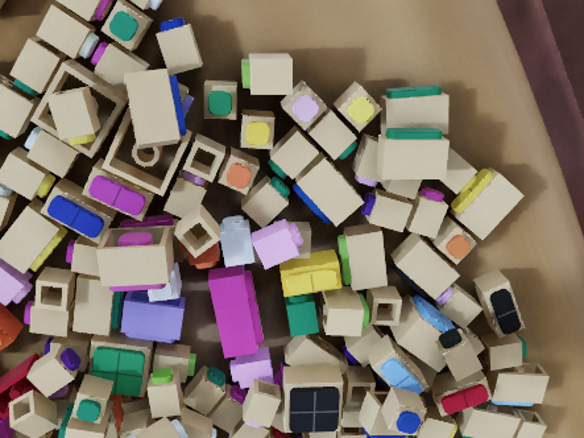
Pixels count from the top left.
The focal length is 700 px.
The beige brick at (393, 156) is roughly 12 mm across.
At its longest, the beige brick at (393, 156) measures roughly 17 mm.
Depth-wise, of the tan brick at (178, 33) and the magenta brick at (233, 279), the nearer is the tan brick.
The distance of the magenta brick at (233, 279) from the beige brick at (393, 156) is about 53 mm.
